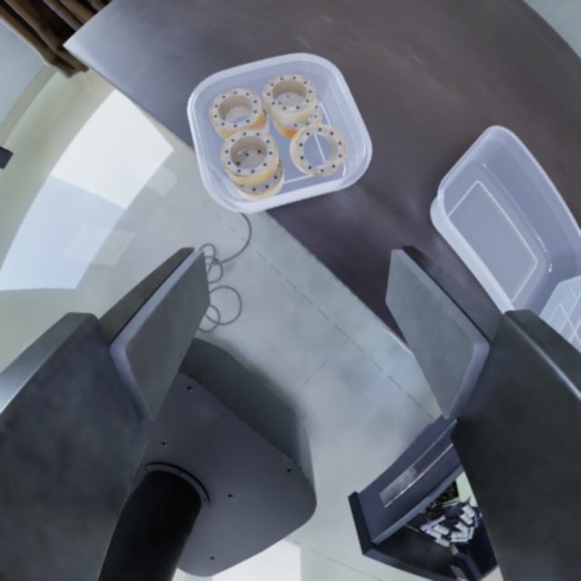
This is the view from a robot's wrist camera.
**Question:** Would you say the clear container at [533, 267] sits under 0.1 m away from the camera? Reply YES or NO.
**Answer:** NO

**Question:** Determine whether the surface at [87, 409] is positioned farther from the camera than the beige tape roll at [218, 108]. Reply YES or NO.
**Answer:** NO

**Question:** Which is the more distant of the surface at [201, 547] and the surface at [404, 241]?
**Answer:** the surface at [201, 547]

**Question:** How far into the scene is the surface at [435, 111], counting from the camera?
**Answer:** about 0.232 m

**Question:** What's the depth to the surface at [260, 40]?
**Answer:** about 0.231 m

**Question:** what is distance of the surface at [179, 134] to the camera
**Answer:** about 0.234 m

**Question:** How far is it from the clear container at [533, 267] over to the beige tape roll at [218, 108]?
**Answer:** about 0.325 m

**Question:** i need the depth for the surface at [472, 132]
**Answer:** about 0.233 m

